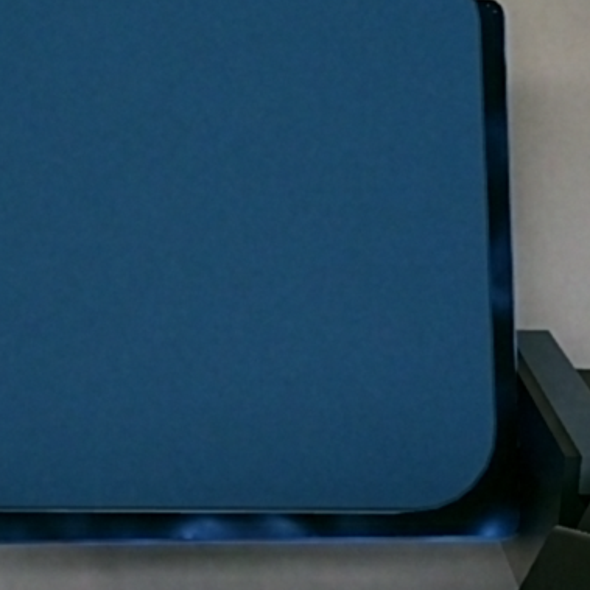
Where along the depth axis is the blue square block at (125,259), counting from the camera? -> 12.2 cm
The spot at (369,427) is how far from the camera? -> 12.0 cm
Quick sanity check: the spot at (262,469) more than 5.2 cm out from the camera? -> yep
